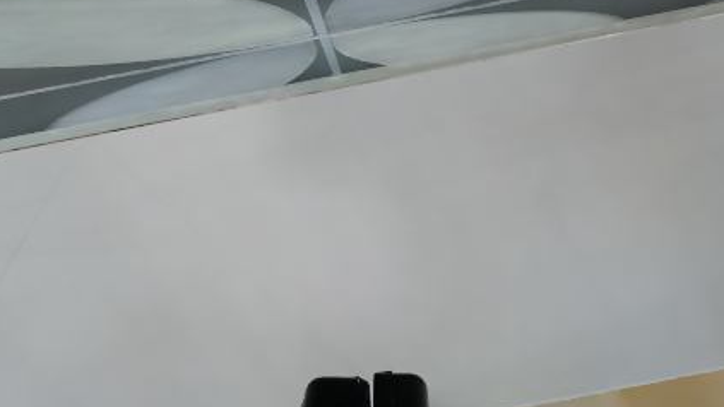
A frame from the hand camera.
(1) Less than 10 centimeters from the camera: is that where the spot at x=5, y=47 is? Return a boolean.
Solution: False
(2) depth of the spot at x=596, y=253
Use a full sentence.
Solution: The depth of the spot at x=596, y=253 is 35.9 centimeters.
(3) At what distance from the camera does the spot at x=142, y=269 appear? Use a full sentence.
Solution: In camera coordinates, the spot at x=142, y=269 has a depth of 36.6 centimeters.
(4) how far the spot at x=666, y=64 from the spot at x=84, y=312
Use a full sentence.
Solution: distance from the spot at x=666, y=64 to the spot at x=84, y=312 is roughly 21.5 centimeters
